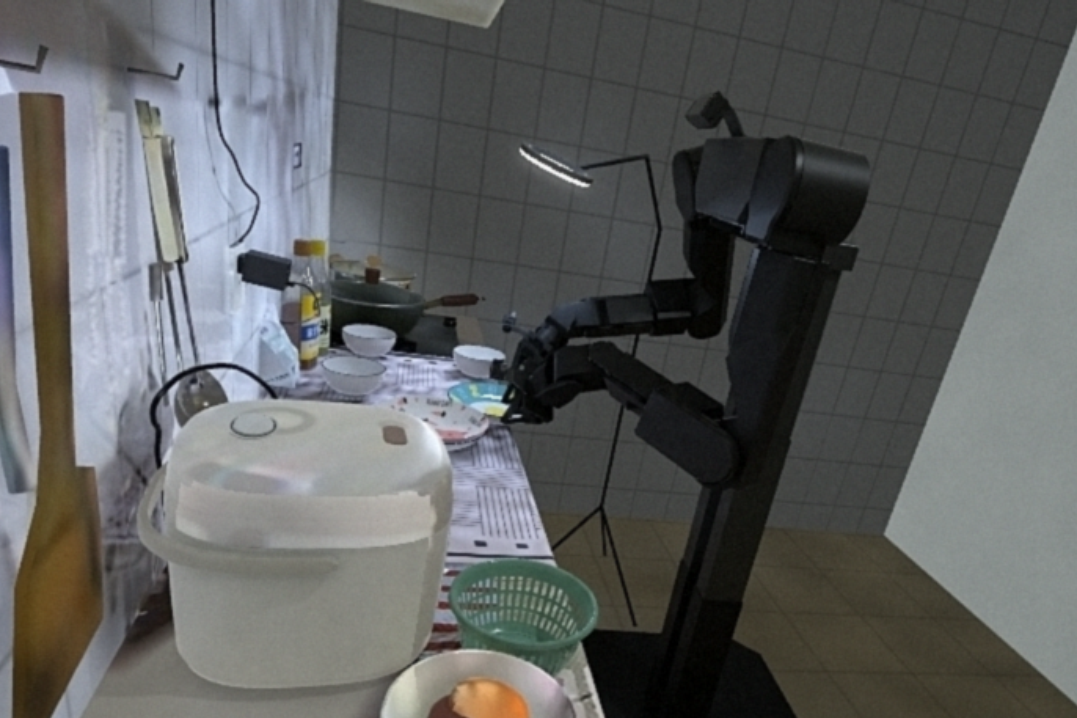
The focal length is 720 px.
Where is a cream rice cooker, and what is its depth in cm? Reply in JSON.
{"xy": [339, 594], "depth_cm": 61.7}
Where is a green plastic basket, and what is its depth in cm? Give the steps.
Pixel: (496, 640)
Endpoints: (449, 588), (588, 633)
Apparent span = √((588 - 449)² + (633 - 588)²) = 146 px
Real span ≈ 14.5 cm
Distance = focal length · real span / apparent span = 720 · 14.5 / 146 = 71.5 cm
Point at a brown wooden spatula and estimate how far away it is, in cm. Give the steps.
Pixel: (74, 545)
Endpoints: (56, 705), (64, 105)
Apparent span = √((64 - 56)² + (705 - 105)²) = 600 px
Real span ≈ 35.1 cm
Distance = focal length · real span / apparent span = 720 · 35.1 / 600 = 42.1 cm
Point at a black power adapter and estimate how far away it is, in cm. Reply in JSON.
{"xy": [280, 267], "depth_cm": 103.9}
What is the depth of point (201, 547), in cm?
57.8
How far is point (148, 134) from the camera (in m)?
0.595
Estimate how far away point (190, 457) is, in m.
0.591
